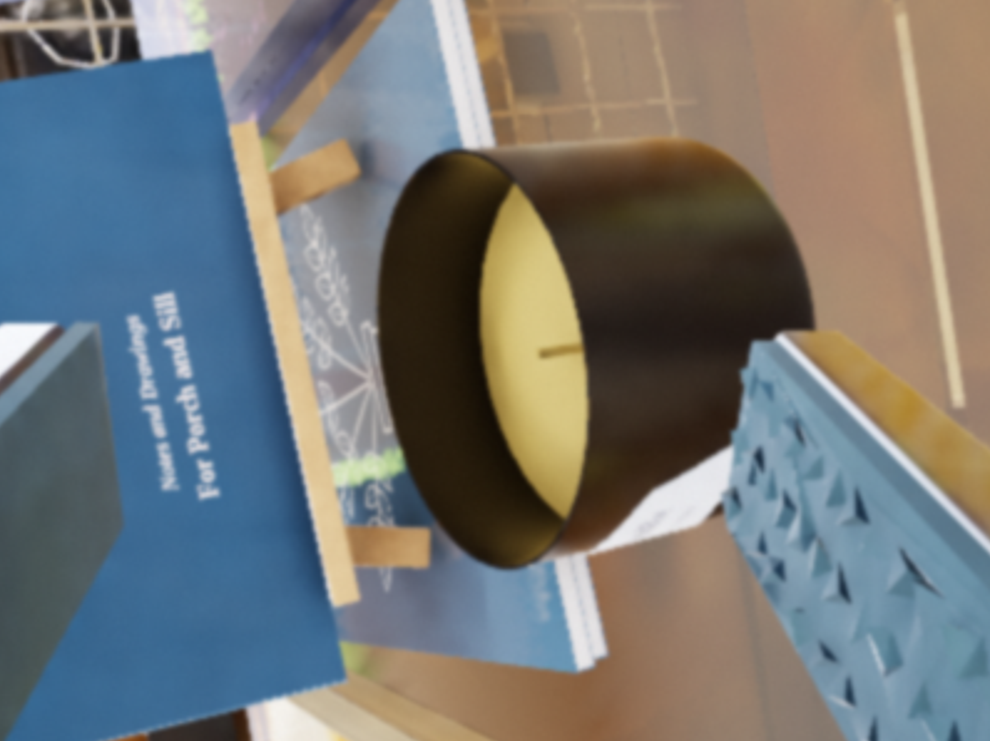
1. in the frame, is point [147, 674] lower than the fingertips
yes
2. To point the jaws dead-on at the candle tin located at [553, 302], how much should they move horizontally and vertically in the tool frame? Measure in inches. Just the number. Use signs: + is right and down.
+0.9, +0.4
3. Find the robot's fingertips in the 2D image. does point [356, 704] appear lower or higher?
lower
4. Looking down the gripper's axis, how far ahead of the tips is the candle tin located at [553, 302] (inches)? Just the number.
3.2
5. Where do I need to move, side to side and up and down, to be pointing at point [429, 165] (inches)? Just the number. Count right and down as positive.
+0.0, -0.5
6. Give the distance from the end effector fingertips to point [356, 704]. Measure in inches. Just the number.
9.2
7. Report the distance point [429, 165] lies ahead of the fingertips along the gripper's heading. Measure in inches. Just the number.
3.0
